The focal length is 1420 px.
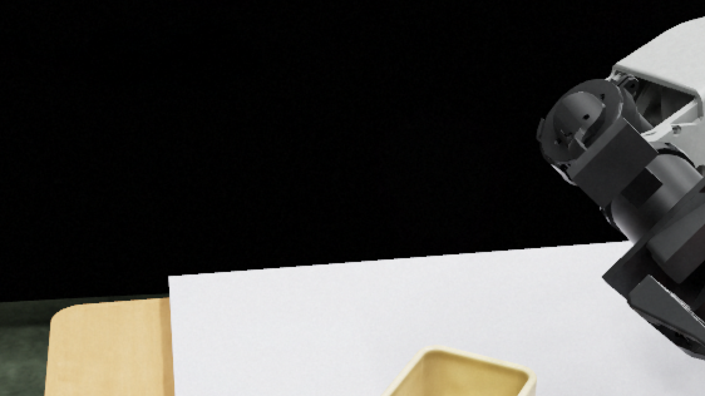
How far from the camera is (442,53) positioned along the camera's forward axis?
6.958ft

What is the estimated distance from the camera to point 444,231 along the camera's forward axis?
2240mm

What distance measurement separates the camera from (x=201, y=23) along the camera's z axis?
6.704 ft

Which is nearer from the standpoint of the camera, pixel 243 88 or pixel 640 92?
pixel 640 92

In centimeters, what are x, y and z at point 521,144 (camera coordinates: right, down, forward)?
(26.5, -8.4, 221.9)

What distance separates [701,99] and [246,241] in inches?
53.90

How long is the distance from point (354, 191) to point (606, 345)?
1.106m

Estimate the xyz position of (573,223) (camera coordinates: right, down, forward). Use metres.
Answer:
(0.364, 0.042, 2.315)

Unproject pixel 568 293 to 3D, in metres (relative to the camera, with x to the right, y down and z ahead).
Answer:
(0.179, 0.079, 1.166)

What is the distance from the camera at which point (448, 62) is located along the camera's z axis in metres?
2.128

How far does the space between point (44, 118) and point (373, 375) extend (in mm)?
1142

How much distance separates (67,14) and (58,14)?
0.012m

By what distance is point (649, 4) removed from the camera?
220.4 centimetres

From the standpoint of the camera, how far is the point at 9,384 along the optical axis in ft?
7.147

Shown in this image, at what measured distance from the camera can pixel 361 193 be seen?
85.84 inches

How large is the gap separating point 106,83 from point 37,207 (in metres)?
0.221

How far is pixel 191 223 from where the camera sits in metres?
2.169

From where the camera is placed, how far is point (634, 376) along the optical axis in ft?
3.462

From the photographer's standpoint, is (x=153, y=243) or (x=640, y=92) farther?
(x=153, y=243)

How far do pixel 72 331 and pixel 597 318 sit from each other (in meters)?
0.426
